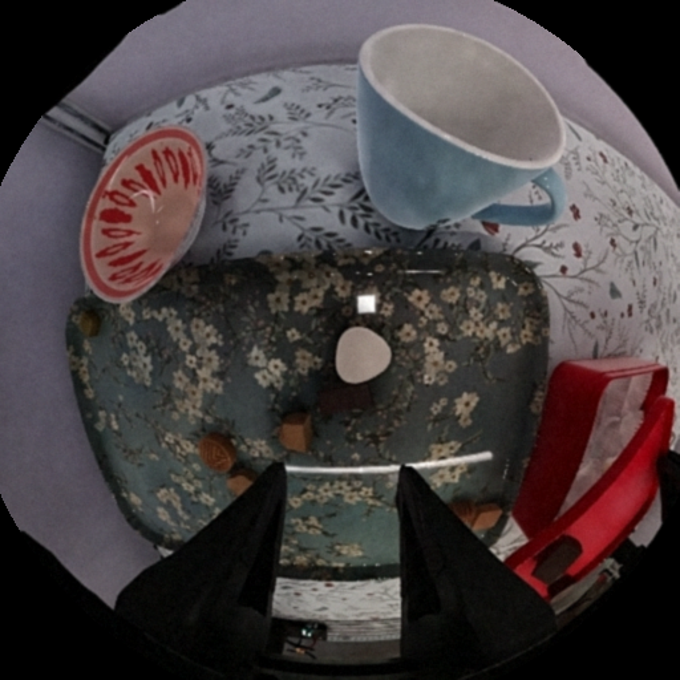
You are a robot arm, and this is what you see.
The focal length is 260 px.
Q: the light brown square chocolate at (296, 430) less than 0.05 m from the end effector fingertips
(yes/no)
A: No.
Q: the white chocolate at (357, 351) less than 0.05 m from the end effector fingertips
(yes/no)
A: No.
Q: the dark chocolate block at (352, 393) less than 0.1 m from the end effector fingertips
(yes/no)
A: Yes.
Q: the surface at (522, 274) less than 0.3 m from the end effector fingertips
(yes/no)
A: Yes.
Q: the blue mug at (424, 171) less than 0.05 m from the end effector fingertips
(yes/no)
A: No.
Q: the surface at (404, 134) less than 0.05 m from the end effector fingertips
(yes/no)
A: No.
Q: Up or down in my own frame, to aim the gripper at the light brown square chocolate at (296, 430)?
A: Down.
